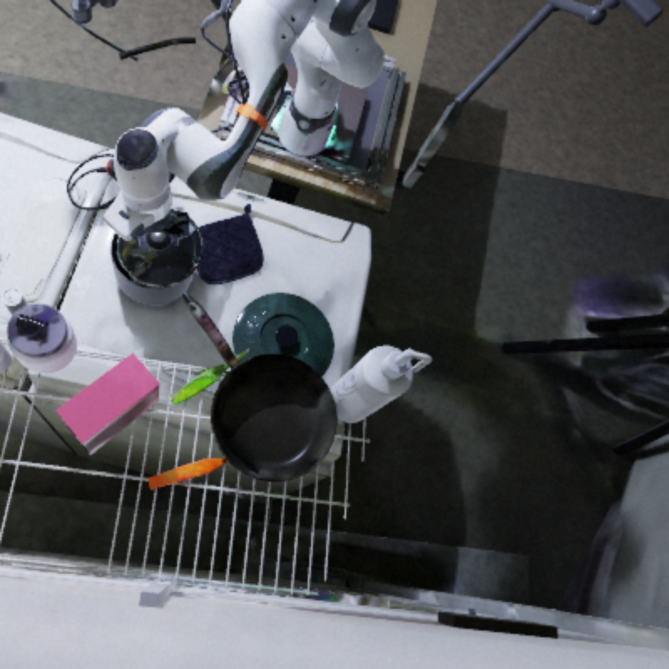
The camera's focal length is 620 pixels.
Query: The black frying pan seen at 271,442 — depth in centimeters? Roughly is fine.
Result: About 106 centimeters from the camera.
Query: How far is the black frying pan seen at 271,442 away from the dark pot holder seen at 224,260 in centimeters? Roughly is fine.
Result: approx 57 centimeters
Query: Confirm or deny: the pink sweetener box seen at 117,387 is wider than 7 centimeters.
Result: Yes.
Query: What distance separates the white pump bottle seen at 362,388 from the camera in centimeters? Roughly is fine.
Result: I'd estimate 93 centimeters.
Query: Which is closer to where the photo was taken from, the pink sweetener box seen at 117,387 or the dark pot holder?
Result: The pink sweetener box, it seems.
